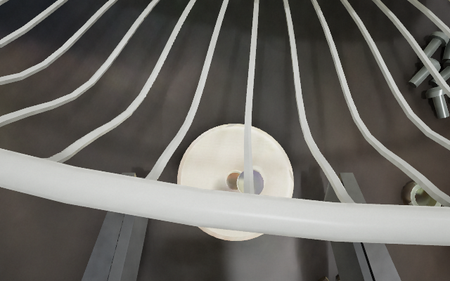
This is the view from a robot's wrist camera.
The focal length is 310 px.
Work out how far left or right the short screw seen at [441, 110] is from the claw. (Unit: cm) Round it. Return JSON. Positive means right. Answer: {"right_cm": 8}
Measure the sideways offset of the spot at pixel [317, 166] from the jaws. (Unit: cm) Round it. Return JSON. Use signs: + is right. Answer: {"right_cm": 3}
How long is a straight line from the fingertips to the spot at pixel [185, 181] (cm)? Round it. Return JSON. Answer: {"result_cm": 2}
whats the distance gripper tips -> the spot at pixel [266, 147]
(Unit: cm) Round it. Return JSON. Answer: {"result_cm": 2}
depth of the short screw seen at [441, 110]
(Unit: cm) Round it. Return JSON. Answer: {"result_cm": 12}
